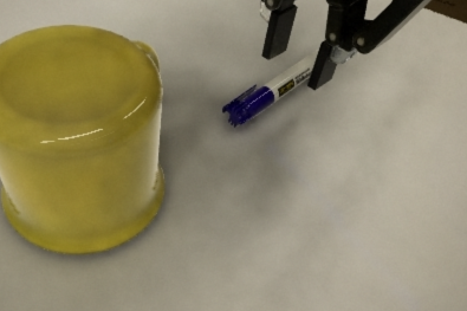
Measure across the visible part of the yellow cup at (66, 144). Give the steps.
Physical size ≈ 12.0 cm
Edge pixels: (65, 25), (68, 254)
Size in the image = √((68 − 65)² + (254 − 25)²) = 229 px
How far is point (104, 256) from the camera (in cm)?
24.9
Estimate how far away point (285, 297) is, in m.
0.24
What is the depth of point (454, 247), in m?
0.28
